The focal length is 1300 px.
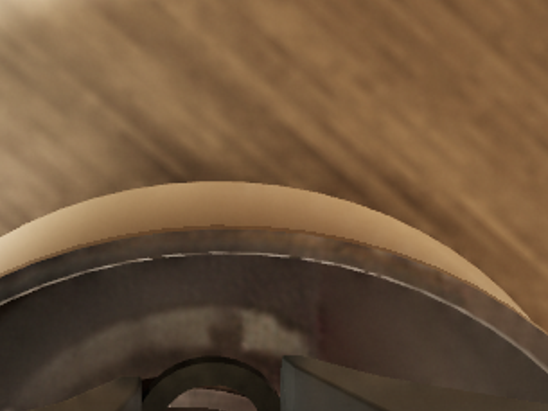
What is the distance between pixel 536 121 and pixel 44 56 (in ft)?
0.261

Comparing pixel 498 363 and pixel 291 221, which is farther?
pixel 498 363

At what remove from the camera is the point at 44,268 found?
0.524ft

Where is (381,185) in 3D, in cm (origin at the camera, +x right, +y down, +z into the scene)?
(1.8, -0.3, 21.5)

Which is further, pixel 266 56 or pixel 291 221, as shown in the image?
pixel 266 56

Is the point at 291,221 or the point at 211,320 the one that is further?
the point at 211,320

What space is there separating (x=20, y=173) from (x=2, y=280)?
0.172 feet

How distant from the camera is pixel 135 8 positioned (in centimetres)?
20.2

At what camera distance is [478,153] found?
0.705 ft

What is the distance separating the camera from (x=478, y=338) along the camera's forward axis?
20.6cm

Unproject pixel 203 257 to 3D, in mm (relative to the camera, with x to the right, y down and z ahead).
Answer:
(-11, 8, 200)

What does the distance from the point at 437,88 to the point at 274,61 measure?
0.087 ft

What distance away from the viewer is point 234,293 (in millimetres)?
203

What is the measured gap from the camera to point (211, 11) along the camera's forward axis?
20.4 cm

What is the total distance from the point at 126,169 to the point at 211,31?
2.6 cm

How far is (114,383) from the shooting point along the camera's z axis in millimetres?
156

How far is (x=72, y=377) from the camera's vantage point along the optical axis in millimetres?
203

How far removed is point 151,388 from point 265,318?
4.1 centimetres

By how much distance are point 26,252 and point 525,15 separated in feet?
0.289

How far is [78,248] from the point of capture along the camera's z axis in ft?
0.523

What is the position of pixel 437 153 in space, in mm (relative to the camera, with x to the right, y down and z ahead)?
(26, -8, 214)
